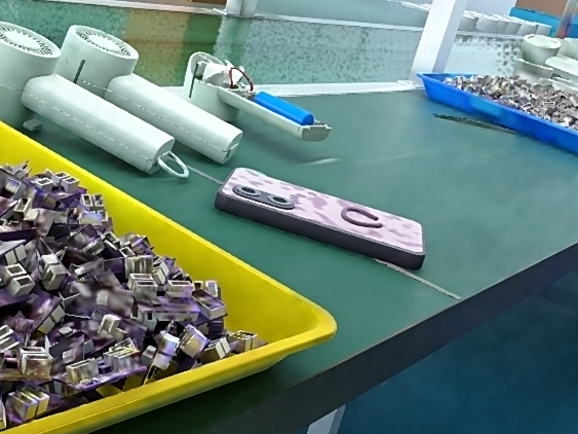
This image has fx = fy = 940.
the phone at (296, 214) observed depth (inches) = 26.8
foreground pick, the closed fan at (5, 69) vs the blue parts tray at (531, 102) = closed fan
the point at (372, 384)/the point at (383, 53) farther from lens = point at (383, 53)
